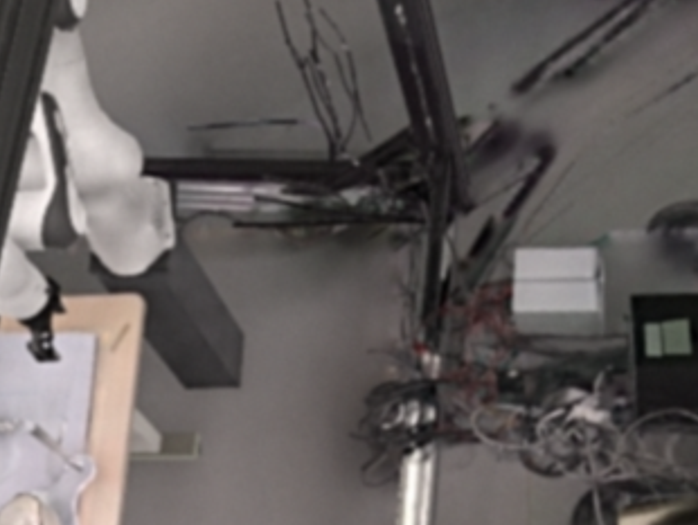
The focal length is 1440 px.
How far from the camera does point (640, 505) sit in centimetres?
253.1

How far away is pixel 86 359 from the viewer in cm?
286.9

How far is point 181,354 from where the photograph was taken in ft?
10.831

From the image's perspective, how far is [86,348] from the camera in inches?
113.40

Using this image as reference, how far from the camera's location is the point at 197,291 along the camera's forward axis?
315.8 cm

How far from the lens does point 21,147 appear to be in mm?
1176

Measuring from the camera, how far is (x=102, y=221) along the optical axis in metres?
2.759

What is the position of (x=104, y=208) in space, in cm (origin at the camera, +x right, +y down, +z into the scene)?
(-46.7, -10.3, 273.7)

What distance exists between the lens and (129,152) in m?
2.614
